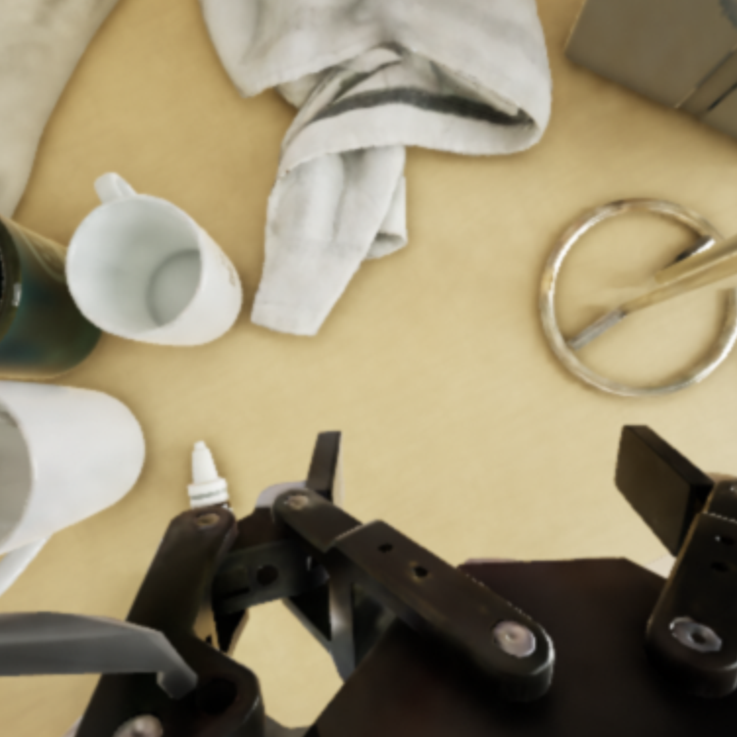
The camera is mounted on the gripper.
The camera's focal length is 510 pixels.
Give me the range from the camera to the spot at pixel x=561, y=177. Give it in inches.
14.0 in

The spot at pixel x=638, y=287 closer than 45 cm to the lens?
yes

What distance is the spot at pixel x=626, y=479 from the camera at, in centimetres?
15.0 cm

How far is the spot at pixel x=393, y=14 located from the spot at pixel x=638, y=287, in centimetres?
23.2 cm

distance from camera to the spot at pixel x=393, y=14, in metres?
0.321 m

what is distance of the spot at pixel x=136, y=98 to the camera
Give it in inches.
14.8 in

